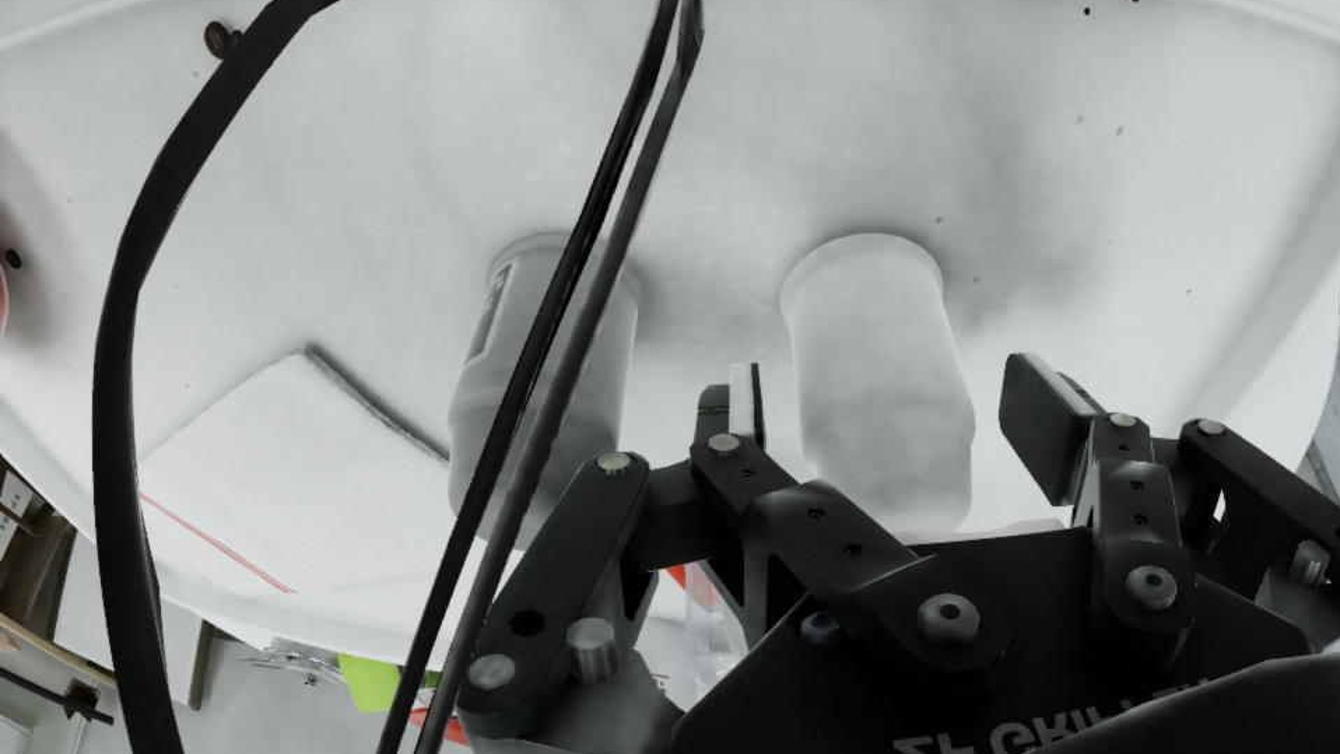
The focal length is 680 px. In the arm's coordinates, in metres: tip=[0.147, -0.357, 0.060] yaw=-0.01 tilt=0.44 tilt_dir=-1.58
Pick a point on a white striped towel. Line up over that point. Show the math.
White striped towel: at (276, 444)
Going straight down, the gripper lands at: (865, 309)
Error right in the picture ≈ -0.225 m
Error up in the picture ≈ -0.067 m
Picture right, in the arm's axes = (cos(yaw), sin(yaw)) = (cos(-0.01), sin(-0.01)) = (1.000, -0.010)
Picture up, in the arm's axes = (-sin(yaw), cos(yaw)) = (0.010, 1.000)
Move = error right × picture right + error up × picture up = -0.225 × (1.000, -0.010) + (-0.067) × (0.010, 1.000) = (-0.226, -0.065) m
Target = tip + move = (0.147, -0.357) + (-0.226, -0.065) = (-0.079, -0.422) m
Length of the move = √((-0.226)² + (-0.065)²) = 0.235 m
Lined up before moving (within 0.02 m)? 0.235 ≥ 0.02, so no
